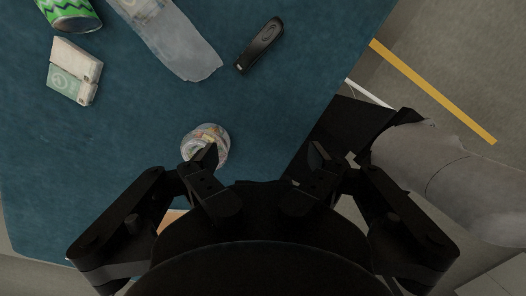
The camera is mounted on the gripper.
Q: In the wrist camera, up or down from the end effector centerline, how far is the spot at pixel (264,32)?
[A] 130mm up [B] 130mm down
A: A
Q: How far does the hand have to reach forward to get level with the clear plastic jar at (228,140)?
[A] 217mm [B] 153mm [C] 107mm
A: A
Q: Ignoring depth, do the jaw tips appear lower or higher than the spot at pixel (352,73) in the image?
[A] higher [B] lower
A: B
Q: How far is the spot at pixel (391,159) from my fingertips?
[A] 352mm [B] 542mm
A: A
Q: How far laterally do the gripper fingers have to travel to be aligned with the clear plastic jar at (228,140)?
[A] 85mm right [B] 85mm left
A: B
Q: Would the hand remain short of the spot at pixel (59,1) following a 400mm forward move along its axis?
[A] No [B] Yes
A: A
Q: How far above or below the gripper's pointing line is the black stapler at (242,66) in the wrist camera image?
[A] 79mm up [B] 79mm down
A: A
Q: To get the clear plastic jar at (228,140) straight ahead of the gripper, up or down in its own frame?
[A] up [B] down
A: B
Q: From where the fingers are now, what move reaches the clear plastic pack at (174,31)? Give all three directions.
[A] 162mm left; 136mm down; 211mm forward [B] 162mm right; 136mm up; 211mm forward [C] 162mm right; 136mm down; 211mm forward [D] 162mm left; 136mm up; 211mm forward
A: D
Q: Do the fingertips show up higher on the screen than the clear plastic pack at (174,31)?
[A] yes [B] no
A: B
